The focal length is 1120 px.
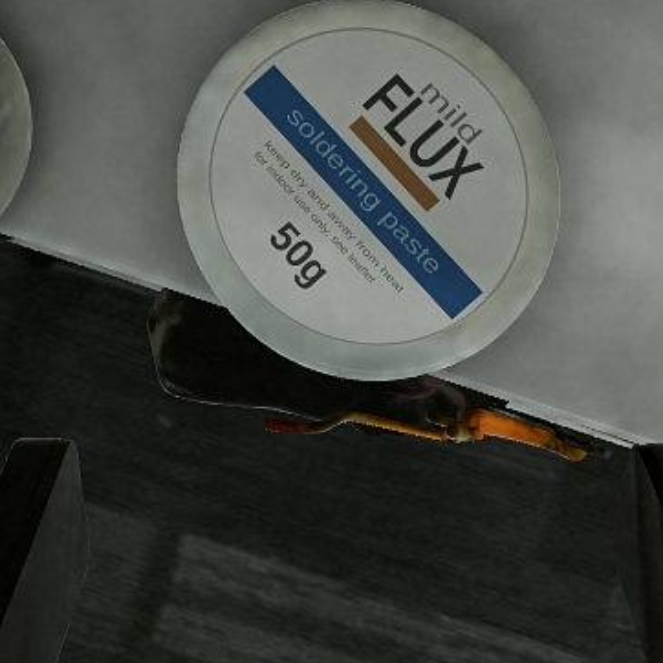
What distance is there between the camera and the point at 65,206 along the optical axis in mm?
210

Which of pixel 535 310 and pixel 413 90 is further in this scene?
pixel 535 310

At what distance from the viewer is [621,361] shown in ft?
0.69

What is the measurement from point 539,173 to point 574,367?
47 millimetres

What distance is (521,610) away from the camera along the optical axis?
126.7 cm

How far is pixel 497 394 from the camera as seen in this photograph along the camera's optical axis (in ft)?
0.69

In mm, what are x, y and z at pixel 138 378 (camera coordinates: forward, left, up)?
(1268, 219, -53)

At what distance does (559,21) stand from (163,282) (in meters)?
0.09

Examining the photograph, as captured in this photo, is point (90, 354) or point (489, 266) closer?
point (489, 266)

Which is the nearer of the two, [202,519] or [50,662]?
[50,662]

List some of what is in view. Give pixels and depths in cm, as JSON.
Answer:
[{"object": "white cylinder", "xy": [325, 173], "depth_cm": 17.9}]

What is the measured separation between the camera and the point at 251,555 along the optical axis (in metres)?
1.27

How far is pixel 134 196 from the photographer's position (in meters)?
0.21

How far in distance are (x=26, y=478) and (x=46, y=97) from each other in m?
0.10

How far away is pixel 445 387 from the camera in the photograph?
22.08 inches

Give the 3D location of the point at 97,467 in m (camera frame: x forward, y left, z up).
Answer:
(1.270, 0.265, -0.155)

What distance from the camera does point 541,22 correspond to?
0.685 feet

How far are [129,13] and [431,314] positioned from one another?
0.277ft
